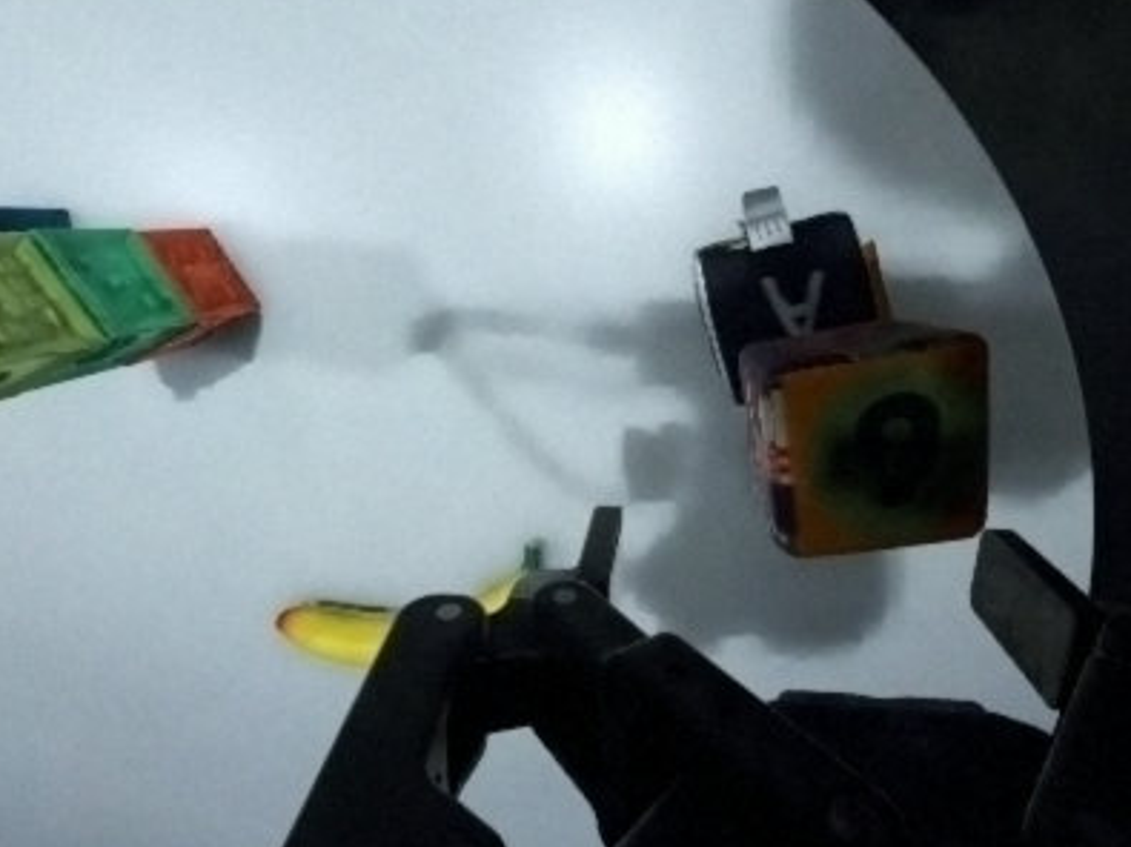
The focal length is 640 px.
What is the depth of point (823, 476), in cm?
23.5
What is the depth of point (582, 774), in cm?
10.1
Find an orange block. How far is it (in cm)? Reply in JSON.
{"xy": [219, 310], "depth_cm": 35.0}
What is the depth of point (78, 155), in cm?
36.2
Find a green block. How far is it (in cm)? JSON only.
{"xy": [127, 313], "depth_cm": 29.6}
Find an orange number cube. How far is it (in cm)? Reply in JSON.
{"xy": [906, 464], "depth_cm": 23.3}
